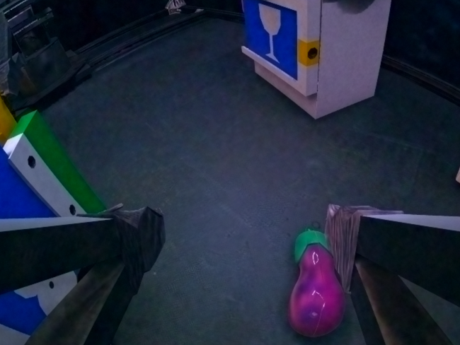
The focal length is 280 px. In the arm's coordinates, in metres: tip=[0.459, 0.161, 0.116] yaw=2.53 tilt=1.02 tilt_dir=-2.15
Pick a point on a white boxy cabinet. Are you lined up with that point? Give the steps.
White boxy cabinet: pixel (25, 141)
Going straight down, the gripper lands at: (265, 305)
Error right in the image ~ -0.133 m
Error up in the image ~ 0.043 m
Image right, in the arm's axes = (cos(yaw), sin(yaw)) = (cos(2.53), sin(2.53)) = (-0.819, 0.574)
Image up, in the arm's axes = (-sin(yaw), cos(yaw)) = (-0.574, -0.819)
Move = error right * image right + error up * image up = -0.133 * (-0.819, 0.574) + 0.043 * (-0.574, -0.819) = (0.084, -0.112) m
New position = tip + move = (0.459, 0.161) + (0.084, -0.112) = (0.543, 0.049) m
Length of the move = sqrt(0.084**2 + (-0.112)**2) = 0.140 m
Lined up (within 0.02 m)? 0.140 >= 0.02, so no
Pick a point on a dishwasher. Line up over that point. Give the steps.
Dishwasher: pixel (346, 65)
Going straight down, the gripper lands at: (265, 305)
Error right in the image ~ 0.093 m
Error up in the image ~ 0.229 m
Image right, in the arm's axes = (cos(yaw), sin(yaw)) = (cos(2.53), sin(2.53)) = (-0.819, 0.574)
Image up, in the arm's axes = (-sin(yaw), cos(yaw)) = (-0.574, -0.819)
Move = error right * image right + error up * image up = 0.093 * (-0.819, 0.574) + 0.229 * (-0.574, -0.819) = (-0.208, -0.134) m
New position = tip + move = (0.459, 0.161) + (-0.208, -0.134) = (0.251, 0.027) m
Length of the move = sqrt((-0.208)**2 + (-0.134)**2) = 0.247 m
Lined up already (within 0.02 m)? 0.247 >= 0.02, so no
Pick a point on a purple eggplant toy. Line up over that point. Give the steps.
Purple eggplant toy: pixel (313, 305)
Going straight down, the gripper lands at: (265, 305)
Error right in the image ~ 0.031 m
Error up in the image ~ -0.010 m
Image right, in the arm's axes = (cos(yaw), sin(yaw)) = (cos(2.53), sin(2.53)) = (-0.819, 0.574)
Image up, in the arm's axes = (-sin(yaw), cos(yaw)) = (-0.574, -0.819)
Move = error right * image right + error up * image up = 0.031 * (-0.819, 0.574) + (-0.010) * (-0.574, -0.819) = (-0.020, 0.026) m
New position = tip + move = (0.459, 0.161) + (-0.020, 0.026) = (0.439, 0.187) m
Length of the move = sqrt((-0.020)**2 + 0.026**2) = 0.033 m
Lined up already (within 0.02 m)? 0.033 >= 0.02, so no
